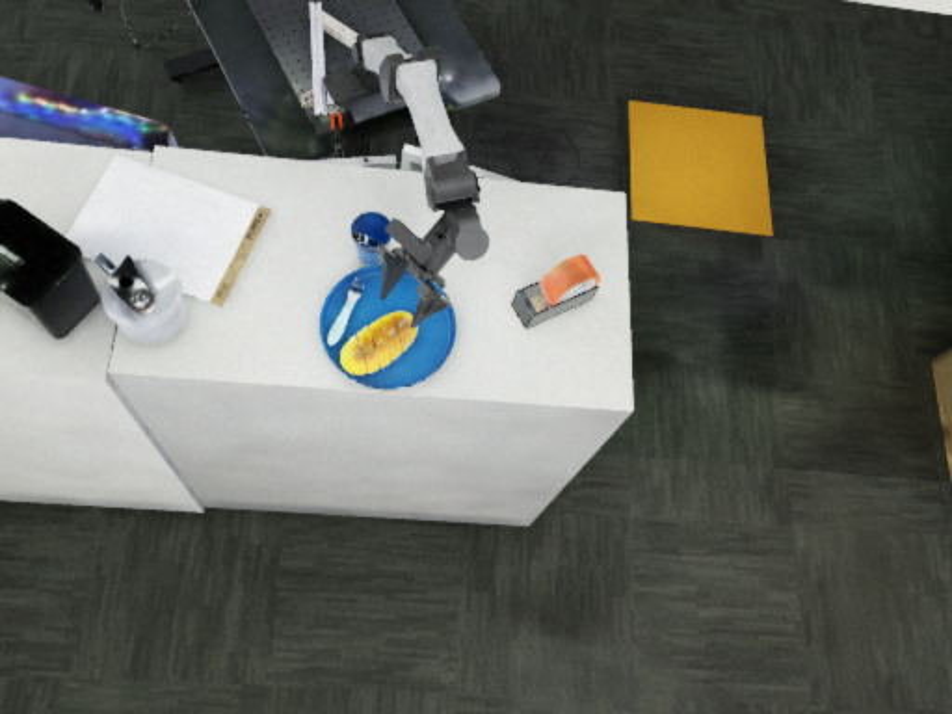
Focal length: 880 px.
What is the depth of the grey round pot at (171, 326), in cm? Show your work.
Actual size ~ 10.1 cm
Edge pixels: (128, 337), (185, 314)
Size in the image = sqrt((185 - 128)**2 + (337 - 314)**2) = 61 px
Distance = focal length * actual size / size in the image = 880 * 10.1 / 61 = 145.7 cm
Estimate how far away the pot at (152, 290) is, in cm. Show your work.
Actual size ~ 12.6 cm
Edge pixels: (102, 290), (181, 290)
Size in the image = 181 - 102 = 79 px
Distance = focal length * actual size / size in the image = 880 * 12.6 / 79 = 140.4 cm
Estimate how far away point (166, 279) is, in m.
1.466
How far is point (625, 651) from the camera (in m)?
2.453
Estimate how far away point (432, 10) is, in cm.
201.0
